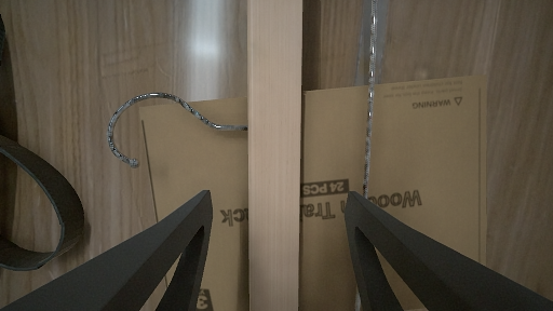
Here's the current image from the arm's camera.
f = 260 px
Input: For this image, determine the depth of the black belt at column 58, row 199. Use cm. Return JSON.
Output: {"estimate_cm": 20.3}
Input: does the camera sit more than 7.3 cm from the wooden bar at column 280, row 210
Return JSON.
Output: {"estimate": true}
Input: At what distance from the camera does the surface at column 165, row 94 appear in cm? Return JSON.
Output: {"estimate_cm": 14.6}
Input: Between the surface at column 362, row 108 and the surface at column 364, row 14, which is nearer the lens? Return JSON.
Output: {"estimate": "surface at column 362, row 108"}
